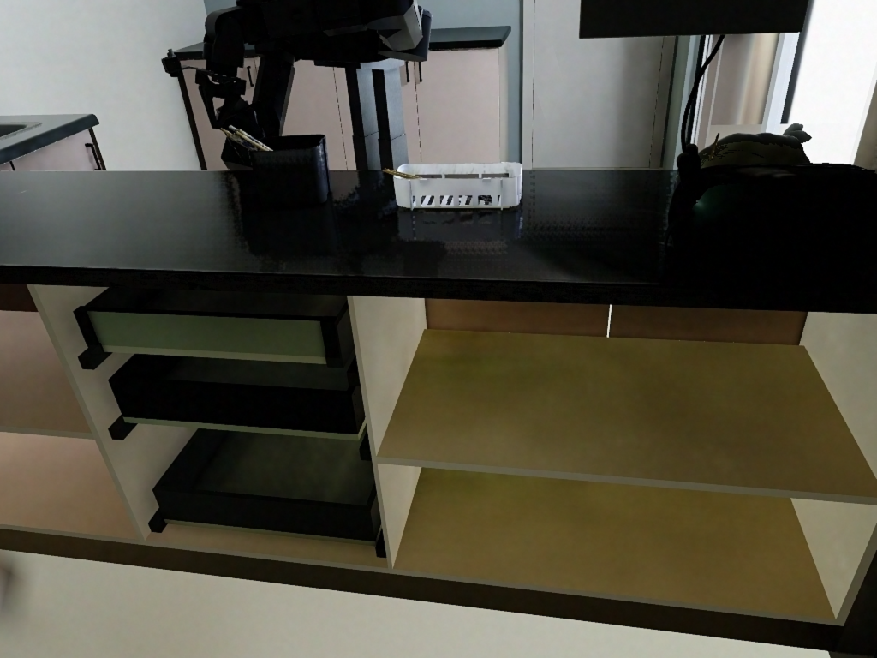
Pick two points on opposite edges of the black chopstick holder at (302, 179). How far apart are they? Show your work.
Physical size ~ 15.7 cm
Edges: (254, 174), (328, 168)
Size in the image = sqrt((328 - 254)**2 + (174 - 168)**2) = 74 px
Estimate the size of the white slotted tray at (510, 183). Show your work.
Physical size ~ 25.1 cm
Edges: (393, 185), (521, 185)
Size in the image = 521 - 393 = 128 px
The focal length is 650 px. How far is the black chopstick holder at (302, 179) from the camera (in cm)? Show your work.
Depth = focal length * physical size / size in the image = 650 * 15.7 / 74 = 137.9 cm
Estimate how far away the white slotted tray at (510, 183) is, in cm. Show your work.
Depth = focal length * physical size / size in the image = 650 * 25.1 / 128 = 127.5 cm
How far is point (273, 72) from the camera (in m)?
1.72
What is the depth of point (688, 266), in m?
1.00
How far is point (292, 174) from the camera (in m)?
1.32
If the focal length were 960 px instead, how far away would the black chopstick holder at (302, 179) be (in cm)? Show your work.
Depth = focal length * physical size / size in the image = 960 * 15.7 / 74 = 203.7 cm
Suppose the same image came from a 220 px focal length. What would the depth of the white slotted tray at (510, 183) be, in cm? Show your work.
Depth = focal length * physical size / size in the image = 220 * 25.1 / 128 = 43.1 cm
